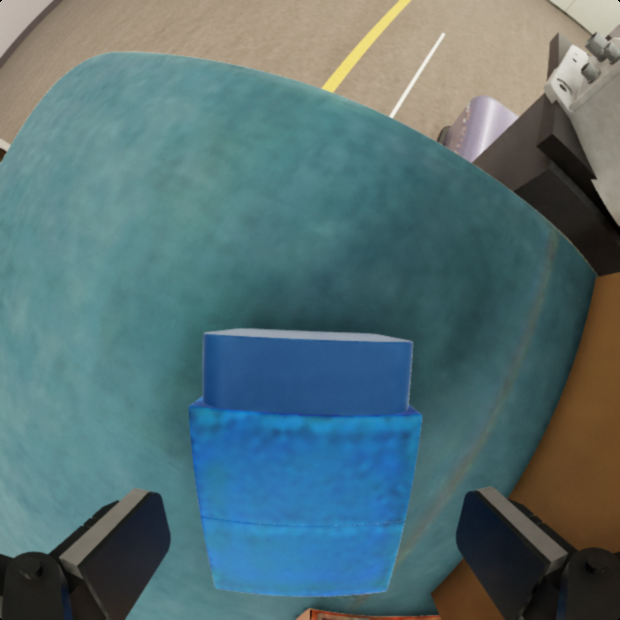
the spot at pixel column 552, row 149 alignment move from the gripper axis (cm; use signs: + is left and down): [-16, -17]
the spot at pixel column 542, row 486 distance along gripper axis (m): 0.04
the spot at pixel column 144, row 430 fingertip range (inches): 4
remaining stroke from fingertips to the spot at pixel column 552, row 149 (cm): 6
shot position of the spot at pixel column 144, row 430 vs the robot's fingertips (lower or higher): higher
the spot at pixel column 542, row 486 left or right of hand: right
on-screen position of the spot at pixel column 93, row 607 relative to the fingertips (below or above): below
